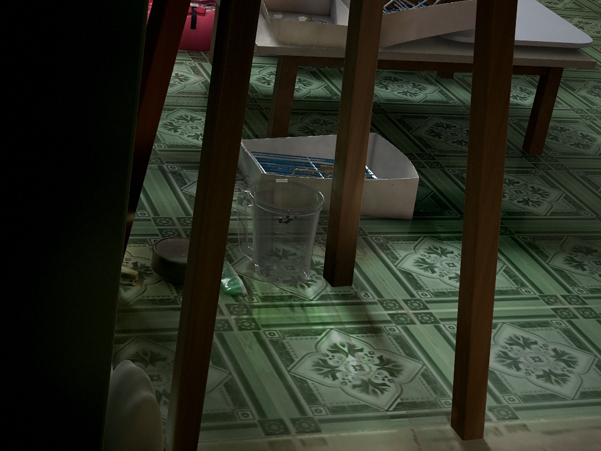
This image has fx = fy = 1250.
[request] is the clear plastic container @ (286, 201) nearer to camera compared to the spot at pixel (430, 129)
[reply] yes
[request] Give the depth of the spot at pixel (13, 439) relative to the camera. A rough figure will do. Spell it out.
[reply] one hundred forty-eight centimetres
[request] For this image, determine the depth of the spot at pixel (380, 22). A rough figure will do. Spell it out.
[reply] one hundred ninety-seven centimetres
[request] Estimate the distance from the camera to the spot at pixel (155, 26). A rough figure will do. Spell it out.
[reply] one hundred eighty-four centimetres
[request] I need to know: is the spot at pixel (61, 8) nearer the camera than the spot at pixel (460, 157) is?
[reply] yes
